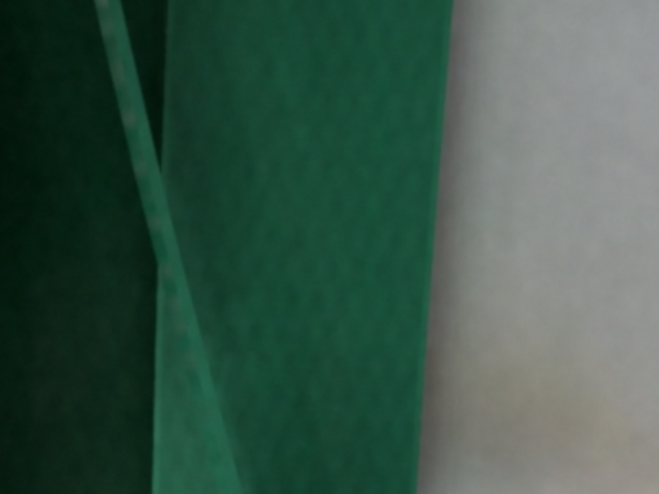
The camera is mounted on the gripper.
<question>Does the green strip located at (217, 442) appear deeper in the image than the surface at (215, 487)?</question>
<answer>nope</answer>
<question>Let me know the depth of the surface at (258, 221).</question>
<answer>Roughly 7.1 cm.</answer>
<question>At what distance from the camera does the surface at (65, 335) appear?</question>
<answer>7.2 cm.</answer>
<question>What distance separates the surface at (96, 445) from the camera?</question>
<answer>About 7.4 cm from the camera.</answer>
